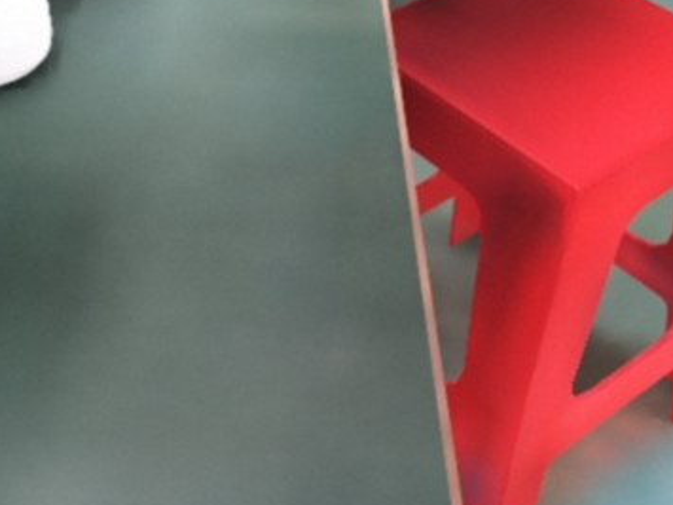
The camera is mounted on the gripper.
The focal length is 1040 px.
The vector from point (509, 46) to the red stool @ (546, 86) has a length of 6.4 cm.
The distance between the camera and the red stool @ (546, 86) comes out to 90.0 cm.
The photo places point (484, 367) at a depth of 97.8 cm.
